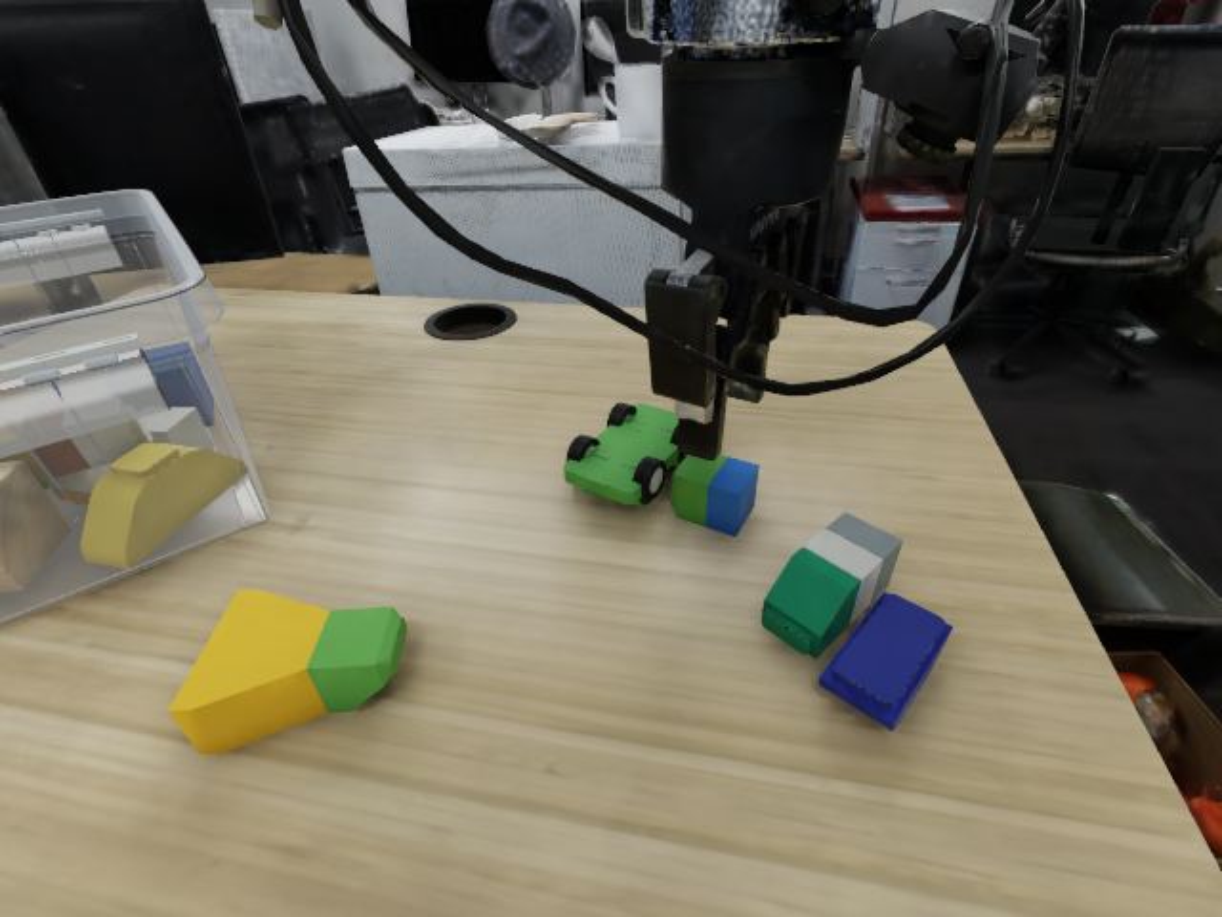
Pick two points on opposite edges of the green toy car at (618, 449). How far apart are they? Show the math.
Physical size ≈ 6.6 cm
Endpoints: (575, 437), (673, 466)
Size in pixels = sqrt((673 - 575)^2 + (466 - 437)^2) = 102 px
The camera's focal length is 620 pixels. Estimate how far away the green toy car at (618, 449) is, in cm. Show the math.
Distance from the camera = focal length * physical size / size in pixels = 620 * 6.6 / 102 = 40.1 cm
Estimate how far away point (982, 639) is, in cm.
30.1
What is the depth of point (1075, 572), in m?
1.198
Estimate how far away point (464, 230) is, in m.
0.910
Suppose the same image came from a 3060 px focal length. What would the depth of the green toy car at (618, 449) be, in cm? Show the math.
Distance from the camera = focal length * physical size / size in pixels = 3060 * 6.6 / 102 = 198.0 cm
